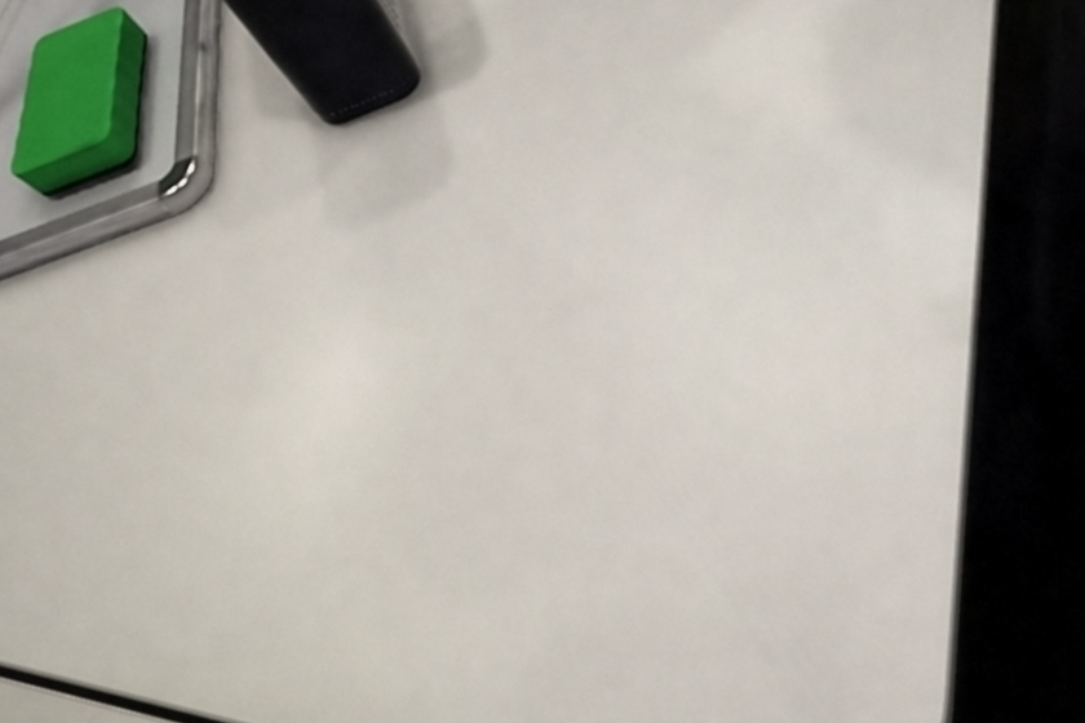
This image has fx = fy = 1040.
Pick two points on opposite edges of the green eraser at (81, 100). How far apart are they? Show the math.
True size ≈ 6.4 cm
Edge pixels: (25, 90), (139, 112)
Size in the image = √((139 − 25)² + (112 − 90)²) = 116 px
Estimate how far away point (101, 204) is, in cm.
51.2
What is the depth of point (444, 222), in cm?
46.1
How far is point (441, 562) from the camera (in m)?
0.37
